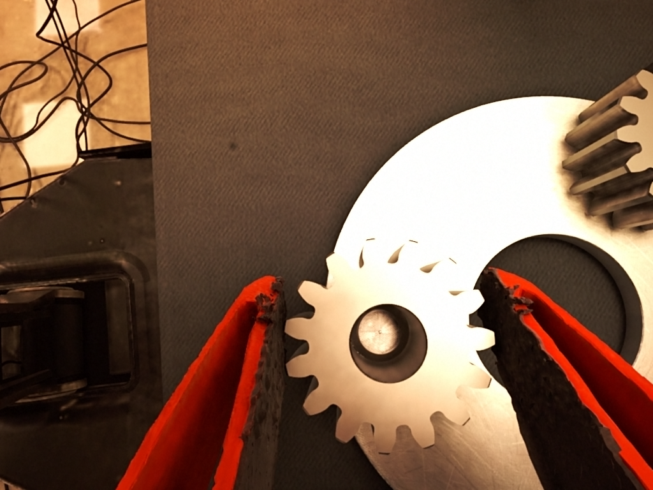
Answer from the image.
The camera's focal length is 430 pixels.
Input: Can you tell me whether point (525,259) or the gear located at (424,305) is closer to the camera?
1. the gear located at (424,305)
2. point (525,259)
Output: 1
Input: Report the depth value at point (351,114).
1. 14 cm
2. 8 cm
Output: 1
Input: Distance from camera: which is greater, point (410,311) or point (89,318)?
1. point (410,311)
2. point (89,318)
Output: 2
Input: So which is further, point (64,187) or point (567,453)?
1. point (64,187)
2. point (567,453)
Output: 1
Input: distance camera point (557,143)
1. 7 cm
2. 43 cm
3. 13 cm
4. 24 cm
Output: 3
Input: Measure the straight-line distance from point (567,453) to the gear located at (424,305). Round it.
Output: 3 cm
